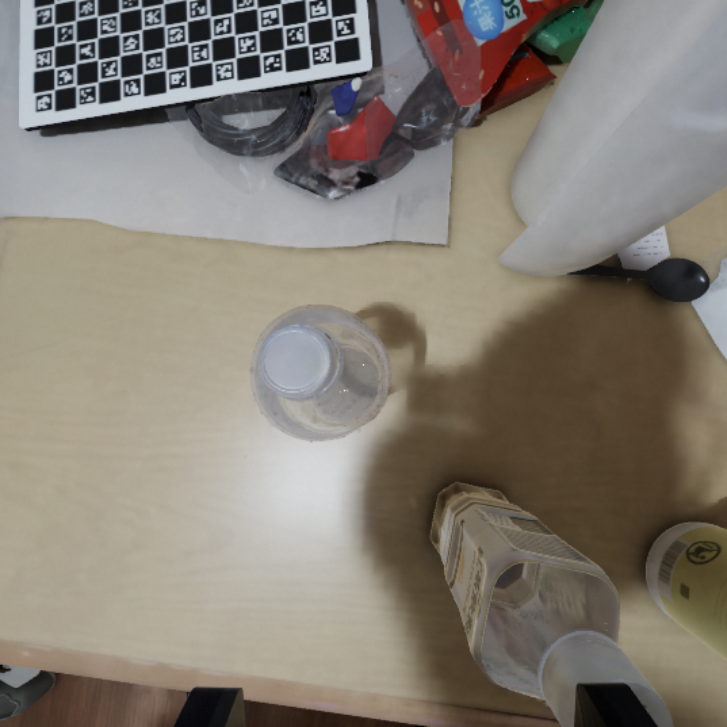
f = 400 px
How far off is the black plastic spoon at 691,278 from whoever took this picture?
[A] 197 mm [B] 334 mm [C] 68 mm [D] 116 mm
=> B
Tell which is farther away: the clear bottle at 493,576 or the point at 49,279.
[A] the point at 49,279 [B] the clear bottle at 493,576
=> A
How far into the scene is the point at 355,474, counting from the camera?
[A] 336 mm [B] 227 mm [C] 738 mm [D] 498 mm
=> A
